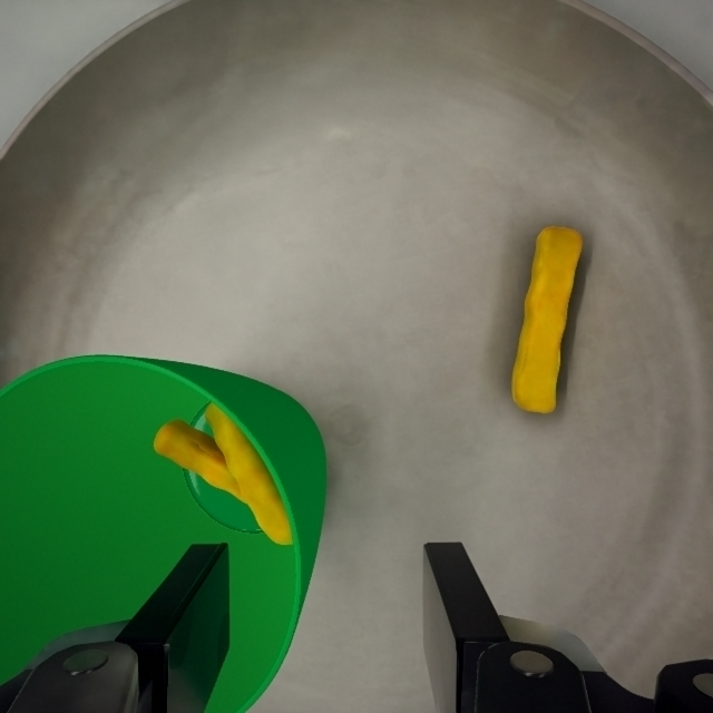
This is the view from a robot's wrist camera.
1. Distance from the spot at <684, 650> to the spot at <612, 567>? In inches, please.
The real-world distance between the spot at <612, 567> and the spot at <684, 650> is approximately 1.1 in.
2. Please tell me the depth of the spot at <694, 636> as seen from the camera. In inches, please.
The spot at <694, 636> has a depth from the camera of 6.3 in.
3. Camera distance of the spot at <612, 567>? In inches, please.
The range from the camera to the spot at <612, 567> is 6.8 in.
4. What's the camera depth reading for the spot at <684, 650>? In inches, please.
The image puts the spot at <684, 650> at a depth of 6.3 in.
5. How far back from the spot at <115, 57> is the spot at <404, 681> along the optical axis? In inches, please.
Behind the spot at <115, 57>, at a greater camera distance, sits the spot at <404, 681>, by 1.1 in.
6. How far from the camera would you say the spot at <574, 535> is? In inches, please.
The depth of the spot at <574, 535> is 6.8 in.
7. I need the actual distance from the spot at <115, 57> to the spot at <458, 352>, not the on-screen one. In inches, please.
Measured in 3D, the distance from the spot at <115, 57> to the spot at <458, 352> is 5.1 in.
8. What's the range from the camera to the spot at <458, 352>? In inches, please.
The camera sees the spot at <458, 352> at a depth of 6.9 in.
